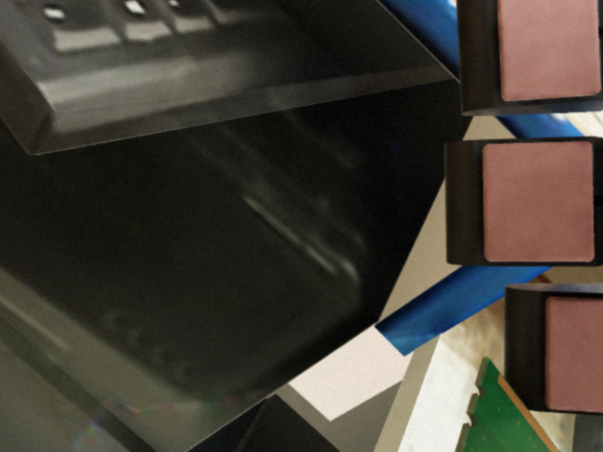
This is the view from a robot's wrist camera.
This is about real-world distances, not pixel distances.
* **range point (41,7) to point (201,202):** 9.0 centimetres
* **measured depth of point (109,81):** 19.9 centimetres
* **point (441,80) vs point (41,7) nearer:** point (41,7)
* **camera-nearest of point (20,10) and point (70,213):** point (20,10)
